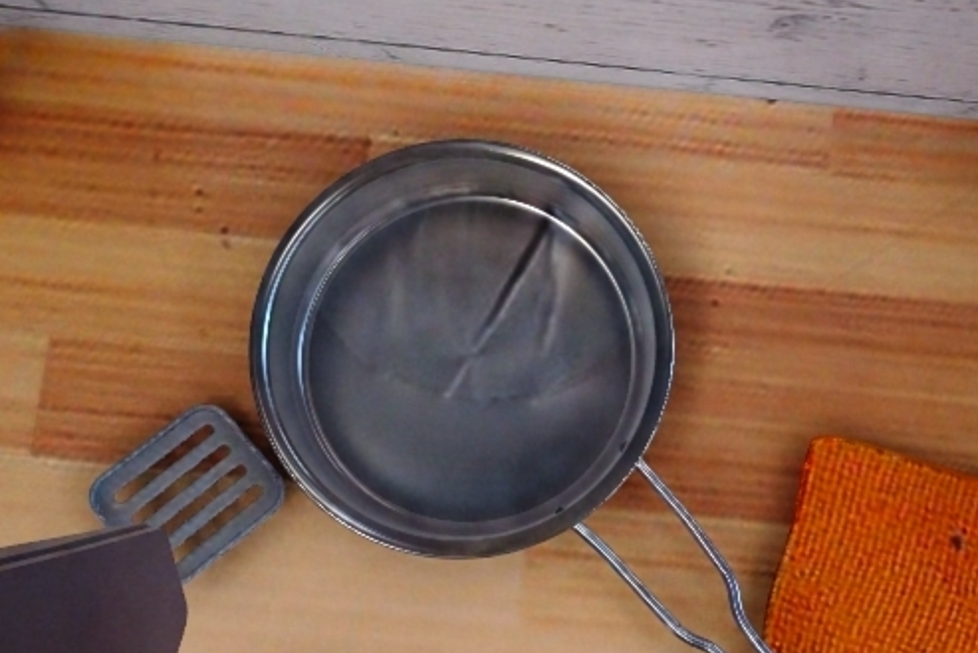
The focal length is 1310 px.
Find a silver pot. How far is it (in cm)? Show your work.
Position in the image: (419, 419)
Edge pixels: (503, 555), (649, 248)
Size in the image = √((649 − 503)² + (555 − 248)²) = 340 px
True size ≈ 7.9 cm
Depth = focal length × true size ÷ size in the image = 1310 × 7.9 ÷ 340 = 30.4 cm
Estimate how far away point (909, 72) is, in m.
0.318
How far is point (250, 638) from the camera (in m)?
0.322
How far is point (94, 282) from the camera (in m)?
0.336
